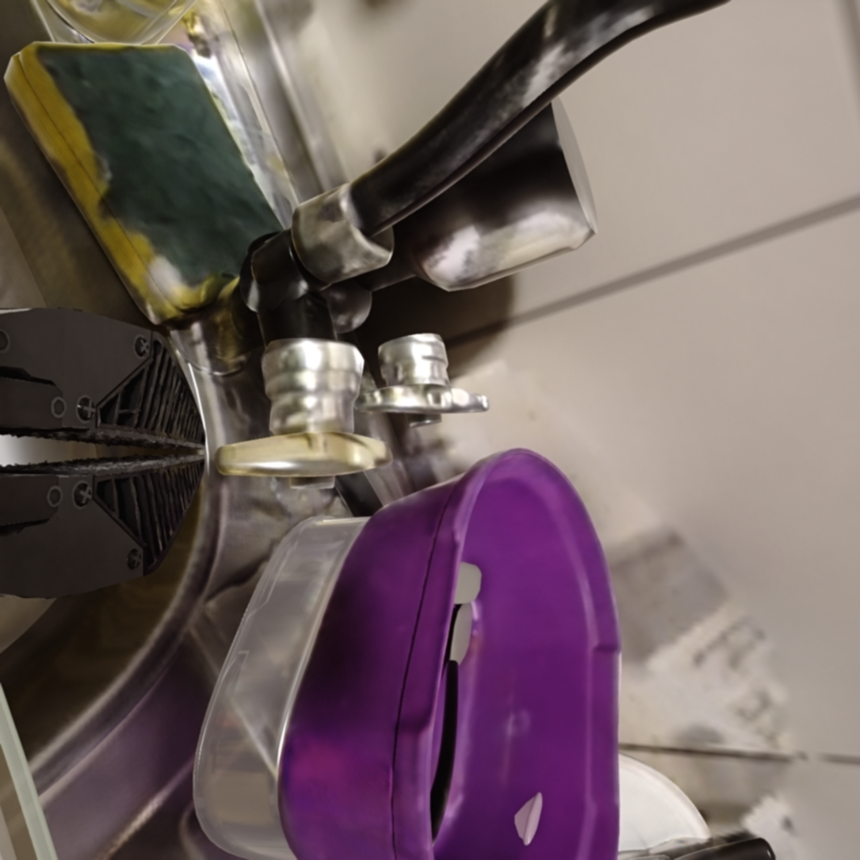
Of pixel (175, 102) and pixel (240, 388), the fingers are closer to pixel (240, 388).
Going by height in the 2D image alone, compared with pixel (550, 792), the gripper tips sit higher.
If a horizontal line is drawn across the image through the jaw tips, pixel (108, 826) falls below it.
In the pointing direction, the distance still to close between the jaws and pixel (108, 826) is 0.9 inches.
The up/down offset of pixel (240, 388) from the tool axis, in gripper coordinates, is 1.3 inches up.
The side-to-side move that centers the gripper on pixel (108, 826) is 1.6 inches to the left.
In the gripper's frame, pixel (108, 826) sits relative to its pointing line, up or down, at 5.2 inches down.
